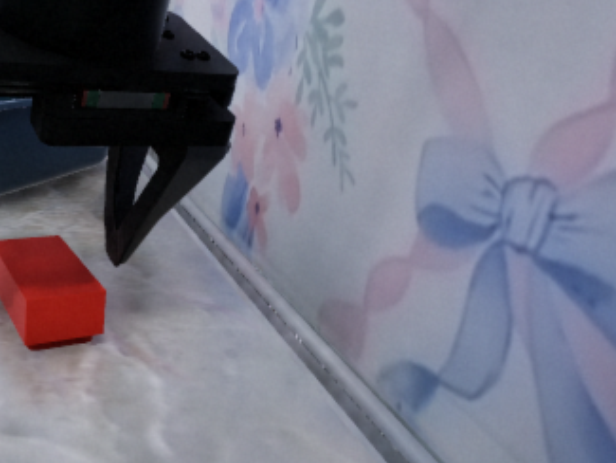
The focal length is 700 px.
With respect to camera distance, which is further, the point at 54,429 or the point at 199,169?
the point at 199,169

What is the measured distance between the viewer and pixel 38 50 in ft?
0.668

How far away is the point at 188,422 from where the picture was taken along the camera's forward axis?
9.48 inches

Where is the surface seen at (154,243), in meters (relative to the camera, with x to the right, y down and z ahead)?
(-0.088, 0.007, 0.391)

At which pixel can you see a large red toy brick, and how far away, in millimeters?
[54, 281], 271 millimeters

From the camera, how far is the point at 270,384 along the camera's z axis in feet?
0.894

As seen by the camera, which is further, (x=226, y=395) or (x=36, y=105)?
(x=226, y=395)

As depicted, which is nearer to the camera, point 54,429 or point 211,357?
point 54,429

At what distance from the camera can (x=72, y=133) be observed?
0.214 meters

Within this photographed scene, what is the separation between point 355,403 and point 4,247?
0.164 meters

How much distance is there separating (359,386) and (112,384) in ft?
0.349

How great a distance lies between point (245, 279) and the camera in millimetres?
406

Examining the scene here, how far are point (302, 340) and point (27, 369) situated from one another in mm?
132

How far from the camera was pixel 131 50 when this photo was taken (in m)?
0.215

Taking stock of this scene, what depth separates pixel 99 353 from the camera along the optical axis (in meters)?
0.271

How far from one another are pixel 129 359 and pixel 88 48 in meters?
0.126

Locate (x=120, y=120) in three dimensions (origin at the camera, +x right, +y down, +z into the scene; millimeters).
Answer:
(-61, -36, 220)

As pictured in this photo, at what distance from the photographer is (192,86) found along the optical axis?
23.0 cm
